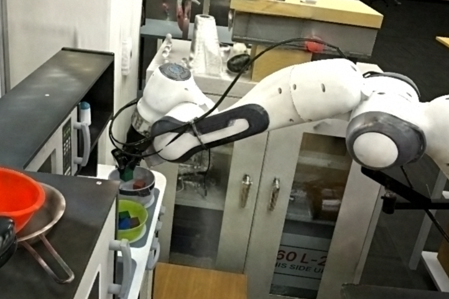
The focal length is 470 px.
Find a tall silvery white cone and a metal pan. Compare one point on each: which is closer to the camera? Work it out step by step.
Tall silvery white cone: at (205, 36), depth ~ 160.1 cm
Metal pan: at (54, 211), depth ~ 58.1 cm
Depths: 58.1 < 160.1
Answer: metal pan
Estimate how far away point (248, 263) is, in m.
1.90
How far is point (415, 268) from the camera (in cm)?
240.7
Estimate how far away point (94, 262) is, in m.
0.57
